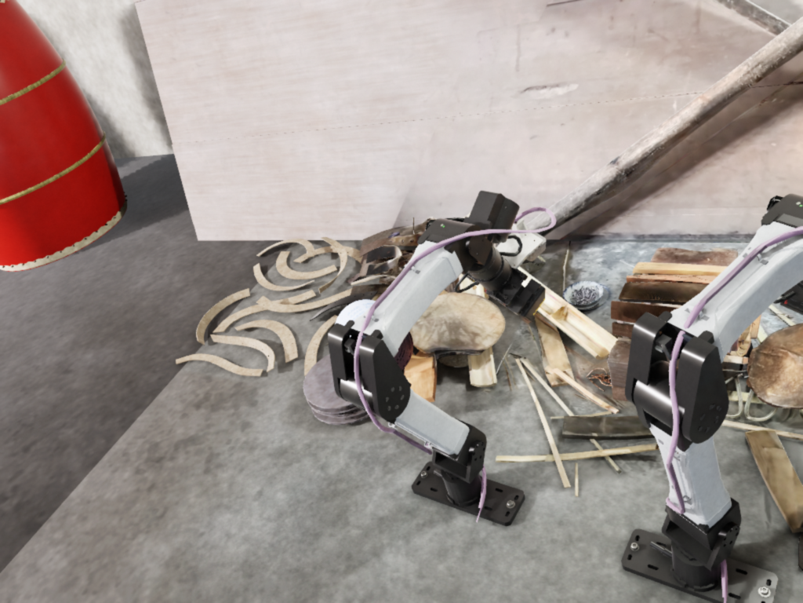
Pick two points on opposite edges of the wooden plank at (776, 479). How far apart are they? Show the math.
True size ≈ 5.0 cm
Endpoints: (766, 485), (795, 470)
Size in pixels = √((795 - 766)² + (485 - 470)²) = 33 px
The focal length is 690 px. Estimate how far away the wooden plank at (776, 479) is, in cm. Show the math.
Distance from the camera = focal length × true size / size in pixels = 690 × 5.0 / 33 = 104.5 cm
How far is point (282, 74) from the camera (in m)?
1.951
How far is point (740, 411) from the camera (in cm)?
118.7
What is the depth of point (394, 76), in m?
1.796
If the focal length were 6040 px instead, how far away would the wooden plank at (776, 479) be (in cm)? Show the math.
Distance from the camera = focal length × true size / size in pixels = 6040 × 5.0 / 33 = 915.2 cm
